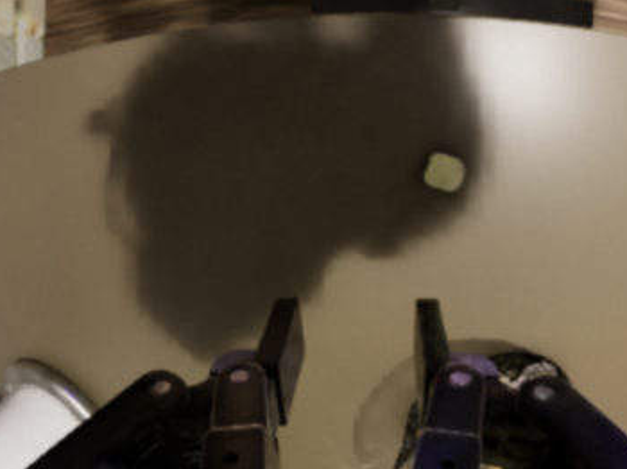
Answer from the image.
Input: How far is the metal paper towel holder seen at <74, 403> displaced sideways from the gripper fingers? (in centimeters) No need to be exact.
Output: 32 centimeters left
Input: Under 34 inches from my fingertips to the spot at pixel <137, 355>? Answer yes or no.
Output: yes
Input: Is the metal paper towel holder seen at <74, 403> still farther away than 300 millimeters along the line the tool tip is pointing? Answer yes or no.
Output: no
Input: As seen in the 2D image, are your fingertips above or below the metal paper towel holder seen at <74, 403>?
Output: above
